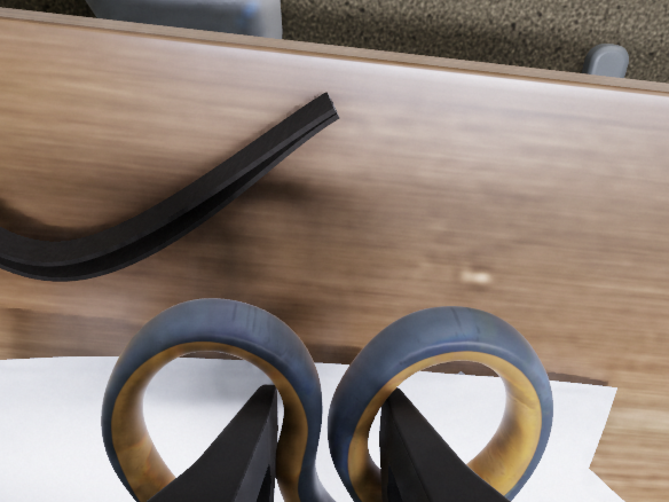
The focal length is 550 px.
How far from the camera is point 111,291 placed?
0.179m

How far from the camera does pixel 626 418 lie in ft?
0.670

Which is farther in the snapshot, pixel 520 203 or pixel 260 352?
pixel 520 203

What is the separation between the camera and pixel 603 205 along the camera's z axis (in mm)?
167

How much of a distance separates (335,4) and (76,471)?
89.1 cm

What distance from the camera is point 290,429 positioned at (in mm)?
99

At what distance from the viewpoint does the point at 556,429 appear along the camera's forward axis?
0.658ft

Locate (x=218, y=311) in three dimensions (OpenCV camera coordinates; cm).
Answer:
(-1.9, 1.0, 9.0)

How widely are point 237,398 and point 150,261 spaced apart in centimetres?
5.2

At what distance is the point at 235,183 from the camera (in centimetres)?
15.2

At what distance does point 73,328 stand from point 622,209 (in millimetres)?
179

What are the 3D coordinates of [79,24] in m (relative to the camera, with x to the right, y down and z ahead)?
(-0.068, -0.061, 0.147)

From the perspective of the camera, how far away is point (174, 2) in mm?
578

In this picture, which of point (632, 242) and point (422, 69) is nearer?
point (422, 69)

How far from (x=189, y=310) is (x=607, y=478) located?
19.8cm

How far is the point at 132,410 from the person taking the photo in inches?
3.84

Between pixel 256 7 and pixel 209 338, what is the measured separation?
59.1 centimetres

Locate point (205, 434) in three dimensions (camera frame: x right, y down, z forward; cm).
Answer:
(-4.3, 6.2, 18.5)

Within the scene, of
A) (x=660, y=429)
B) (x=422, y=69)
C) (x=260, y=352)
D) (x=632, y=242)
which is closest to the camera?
(x=260, y=352)

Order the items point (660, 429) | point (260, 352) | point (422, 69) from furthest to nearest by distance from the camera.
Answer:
point (660, 429) > point (422, 69) > point (260, 352)

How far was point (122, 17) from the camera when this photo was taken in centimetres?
61.1

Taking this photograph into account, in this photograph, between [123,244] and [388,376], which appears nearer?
[388,376]

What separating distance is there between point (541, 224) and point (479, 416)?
71mm
